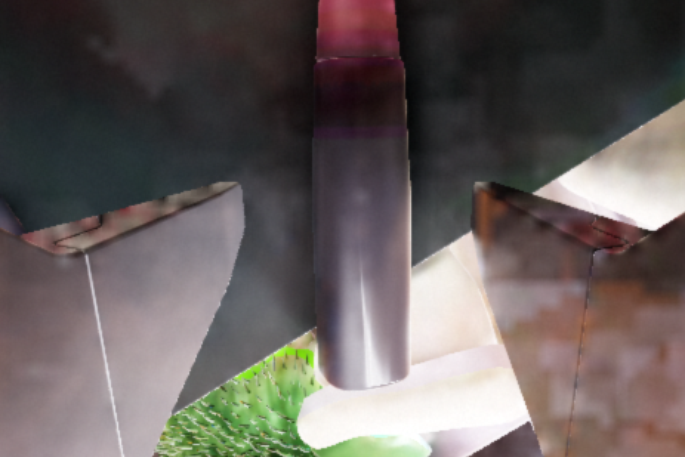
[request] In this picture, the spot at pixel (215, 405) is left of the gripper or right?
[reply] Left
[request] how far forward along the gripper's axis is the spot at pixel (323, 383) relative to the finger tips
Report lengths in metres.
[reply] 0.248 metres
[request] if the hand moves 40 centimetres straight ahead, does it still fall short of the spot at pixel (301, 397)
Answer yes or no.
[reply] No
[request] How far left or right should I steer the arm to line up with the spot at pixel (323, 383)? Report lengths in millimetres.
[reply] 39 millimetres left
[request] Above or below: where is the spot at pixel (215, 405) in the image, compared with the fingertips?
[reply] Below
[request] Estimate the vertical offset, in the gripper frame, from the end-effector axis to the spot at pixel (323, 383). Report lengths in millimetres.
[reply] 251 millimetres down
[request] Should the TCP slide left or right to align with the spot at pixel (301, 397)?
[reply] Left
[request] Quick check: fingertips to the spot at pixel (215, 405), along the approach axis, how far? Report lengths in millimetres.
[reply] 268 millimetres
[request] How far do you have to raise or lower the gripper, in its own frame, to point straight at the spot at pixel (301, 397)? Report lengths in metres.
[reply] 0.274 metres down
